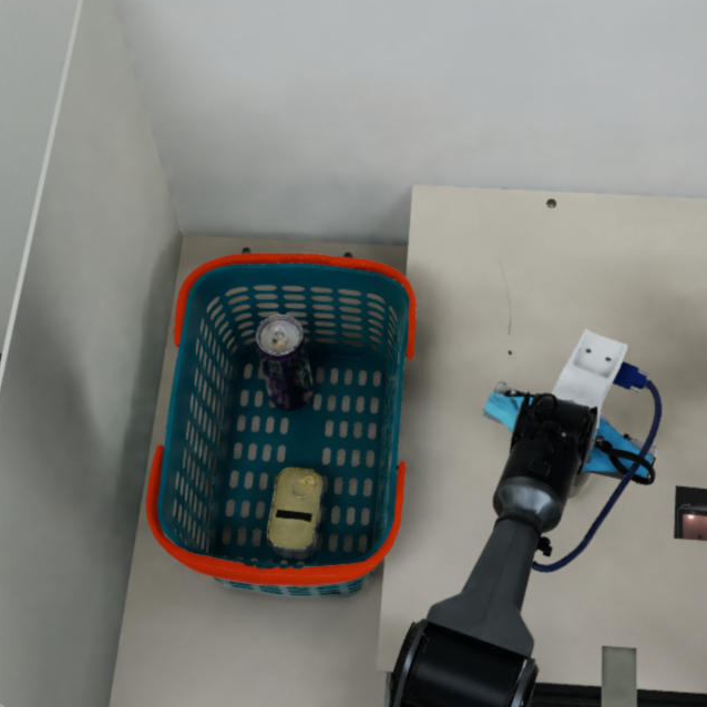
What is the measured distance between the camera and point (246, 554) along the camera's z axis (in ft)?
5.293

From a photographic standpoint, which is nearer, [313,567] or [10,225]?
[313,567]

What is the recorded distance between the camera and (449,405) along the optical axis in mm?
1534

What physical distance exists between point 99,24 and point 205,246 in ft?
1.604

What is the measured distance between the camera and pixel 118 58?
144.1 centimetres

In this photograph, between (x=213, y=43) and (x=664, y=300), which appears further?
(x=664, y=300)

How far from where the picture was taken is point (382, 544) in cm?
140.8

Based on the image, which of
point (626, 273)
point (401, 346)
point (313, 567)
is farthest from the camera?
point (626, 273)

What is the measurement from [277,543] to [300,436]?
164 mm

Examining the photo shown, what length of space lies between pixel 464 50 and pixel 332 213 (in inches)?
14.84

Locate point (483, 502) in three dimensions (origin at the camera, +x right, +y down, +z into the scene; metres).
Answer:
(0.143, 0.163, 1.481)

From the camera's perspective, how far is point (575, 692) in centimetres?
138.9

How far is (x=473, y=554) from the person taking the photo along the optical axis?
1455mm

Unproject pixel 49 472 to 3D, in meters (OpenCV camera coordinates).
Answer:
(-0.285, 0.112, 1.270)

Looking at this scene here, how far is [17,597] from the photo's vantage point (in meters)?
1.193

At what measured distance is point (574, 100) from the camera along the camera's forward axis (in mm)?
1492

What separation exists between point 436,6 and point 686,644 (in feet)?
2.312

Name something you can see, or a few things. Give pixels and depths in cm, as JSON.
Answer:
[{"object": "teal basket", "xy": [296, 270], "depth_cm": 158.0}, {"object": "purple can", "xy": [291, 352], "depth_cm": 156.1}, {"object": "rectangular tin", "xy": [289, 528], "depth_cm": 157.6}]
